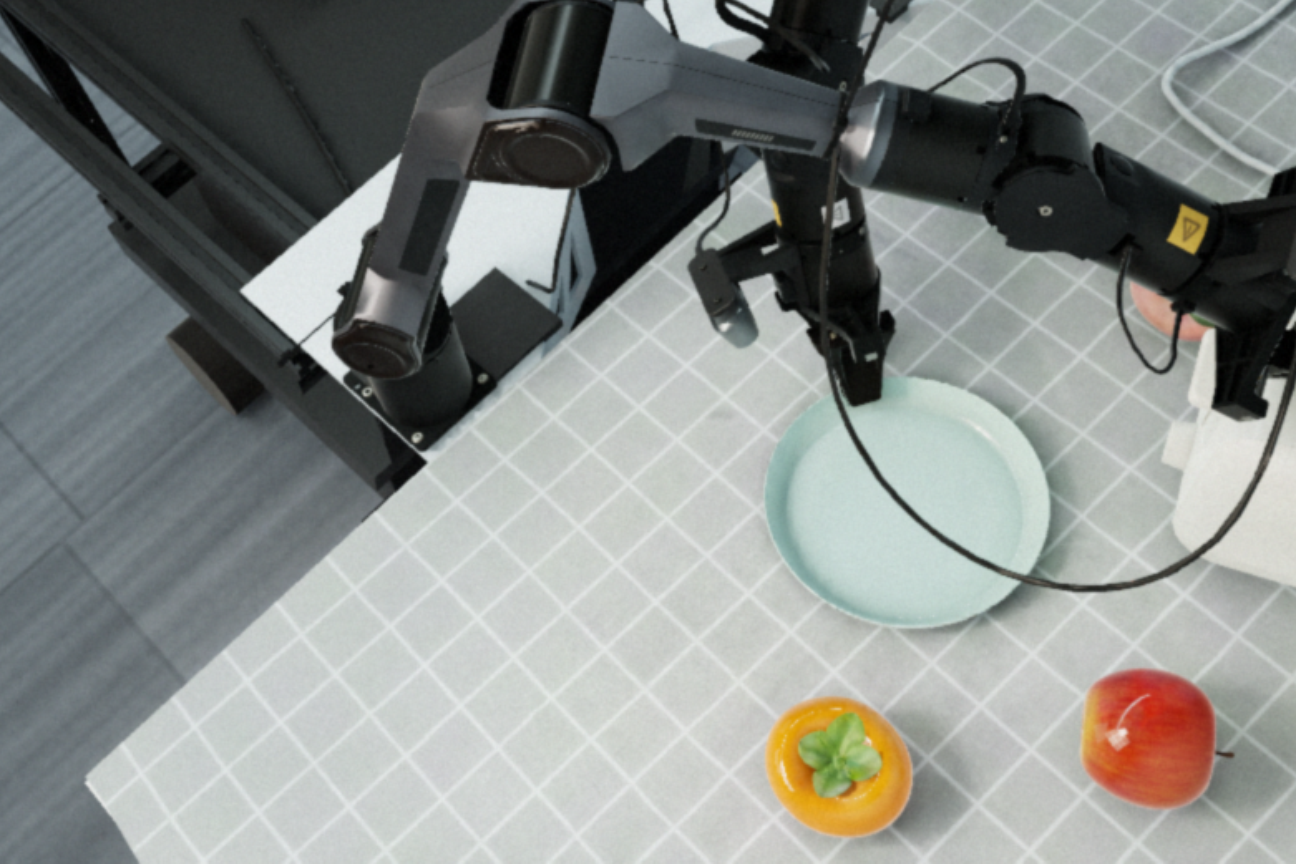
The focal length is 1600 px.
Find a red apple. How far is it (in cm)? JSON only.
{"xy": [1129, 727], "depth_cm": 90.6}
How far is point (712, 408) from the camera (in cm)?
114.8
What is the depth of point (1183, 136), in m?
1.193
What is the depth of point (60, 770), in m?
1.909
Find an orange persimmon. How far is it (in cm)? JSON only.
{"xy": [853, 780], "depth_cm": 93.9}
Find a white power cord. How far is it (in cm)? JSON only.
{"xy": [1255, 25], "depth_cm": 122.4}
